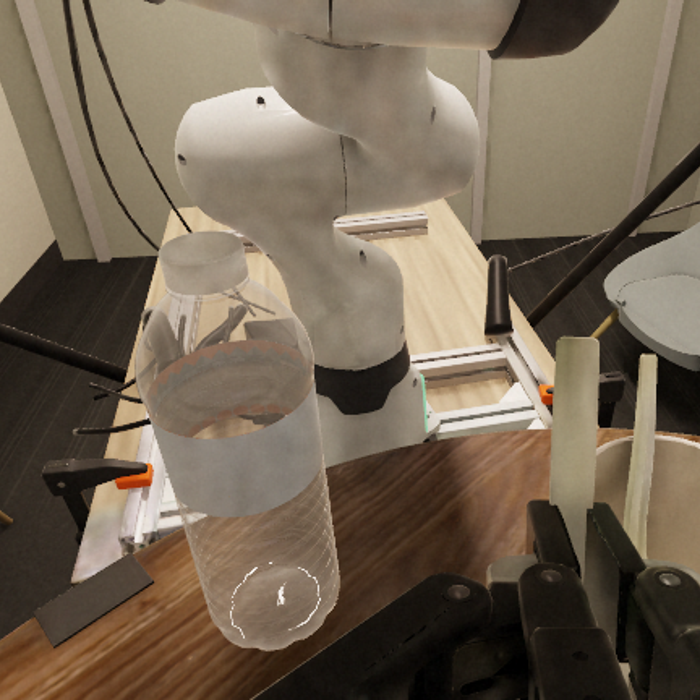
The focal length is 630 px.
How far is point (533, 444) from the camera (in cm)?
41.9
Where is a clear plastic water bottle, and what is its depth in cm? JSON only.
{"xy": [240, 512], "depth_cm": 24.2}
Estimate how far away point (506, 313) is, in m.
0.89
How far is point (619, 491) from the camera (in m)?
0.29
